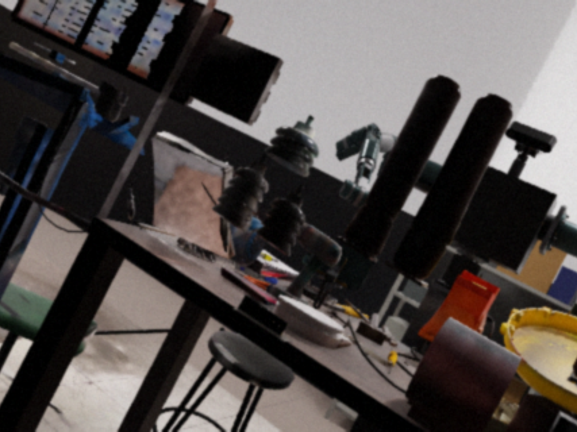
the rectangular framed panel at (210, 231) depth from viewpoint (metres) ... 1.21
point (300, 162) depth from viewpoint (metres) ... 1.05
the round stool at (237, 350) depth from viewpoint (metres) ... 1.90
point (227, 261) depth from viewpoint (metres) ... 1.47
